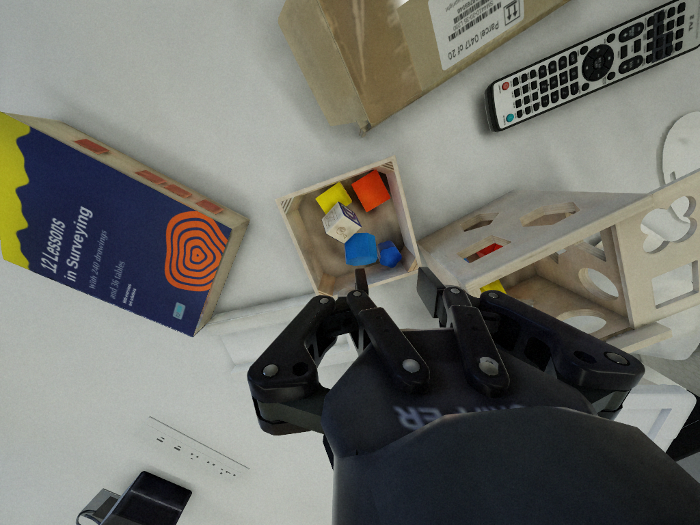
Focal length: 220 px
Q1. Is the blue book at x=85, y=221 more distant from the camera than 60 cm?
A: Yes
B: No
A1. B

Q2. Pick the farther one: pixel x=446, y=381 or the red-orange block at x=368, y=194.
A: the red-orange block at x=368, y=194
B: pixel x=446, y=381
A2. A

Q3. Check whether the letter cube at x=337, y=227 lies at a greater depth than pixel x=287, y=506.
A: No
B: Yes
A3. A

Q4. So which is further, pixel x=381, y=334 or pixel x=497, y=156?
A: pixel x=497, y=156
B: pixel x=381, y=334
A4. A

